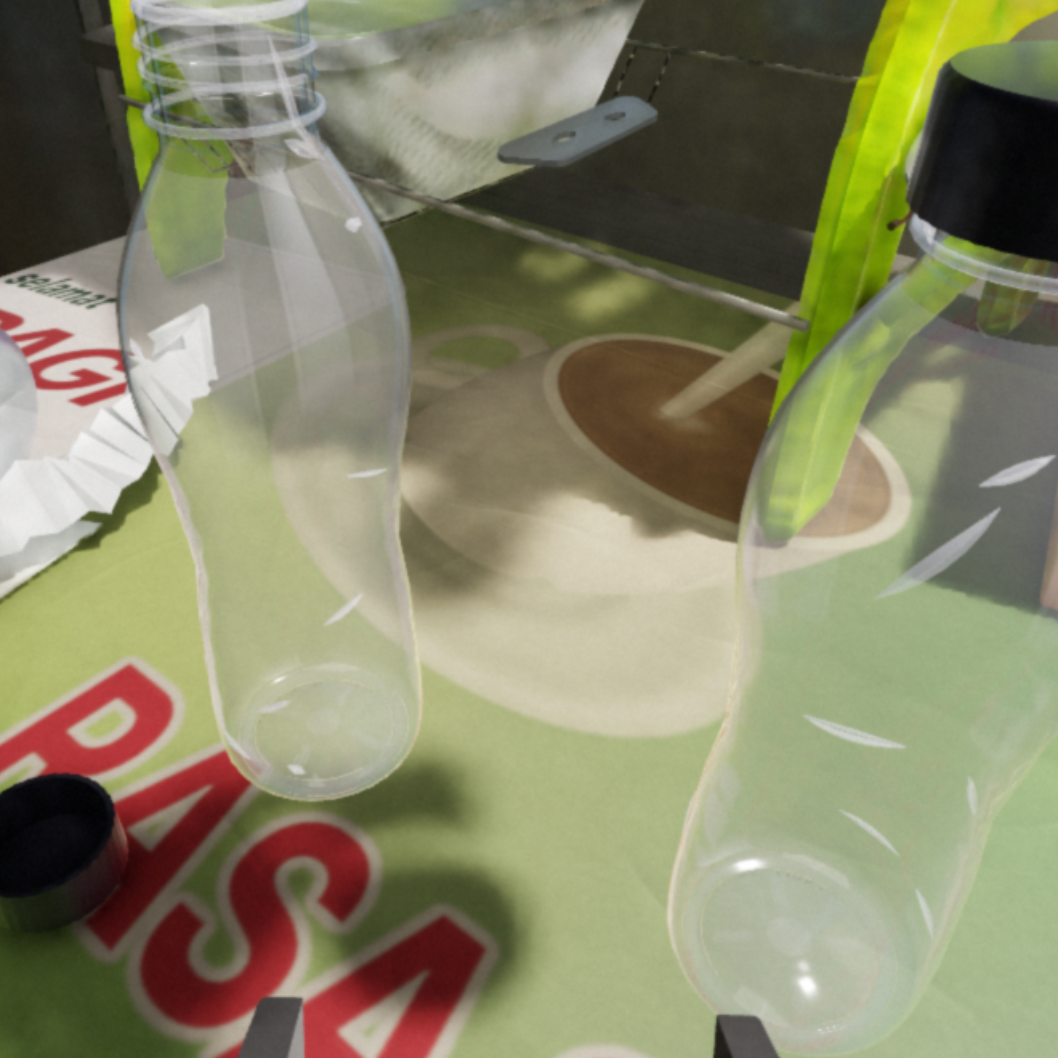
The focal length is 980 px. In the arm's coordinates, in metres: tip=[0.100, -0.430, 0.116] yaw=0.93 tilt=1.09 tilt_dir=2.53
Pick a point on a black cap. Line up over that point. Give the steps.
Black cap: pixel (10, 845)
Going straight down, the gripper lands: below the picture
Error right in the picture ≈ -0.141 m
Error up in the picture ≈ 0.086 m
Picture right, in the arm's axes = (cos(yaw), sin(yaw)) = (cos(0.93), sin(0.93)) = (0.598, 0.802)
Picture up, in the arm's axes = (-sin(yaw), cos(yaw)) = (-0.802, 0.598)
Move = error right × picture right + error up × picture up = -0.141 × (0.598, 0.802) + 0.086 × (-0.802, 0.598) = (-0.153, -0.062) m
Goal = tip + move = (0.100, -0.430) + (-0.153, -0.062) = (-0.053, -0.492) m
Distance to move = √((-0.153)² + (-0.062)²) = 0.165 m
Lined up before moving (within 0.02 m)? 0.165 ≥ 0.02, so no
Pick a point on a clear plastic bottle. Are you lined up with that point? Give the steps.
Clear plastic bottle: pixel (297, 363)
Going straight down, the gripper lands: below the picture
Error right in the picture ≈ -0.044 m
Error up in the picture ≈ 0.103 m
Picture right, in the arm's axes = (cos(yaw), sin(yaw)) = (cos(0.93), sin(0.93)) = (0.598, 0.802)
Picture up, in the arm's axes = (-sin(yaw), cos(yaw)) = (-0.802, 0.598)
Move = error right × picture right + error up × picture up = -0.044 × (0.598, 0.802) + 0.103 × (-0.802, 0.598) = (-0.109, 0.026) m
Goal = tip + move = (0.100, -0.430) + (-0.109, 0.026) = (-0.009, -0.404) m
Distance to move = √((-0.109)² + 0.026²) = 0.112 m
Lined up (within 0.02 m)? 0.112 ≥ 0.02, so no
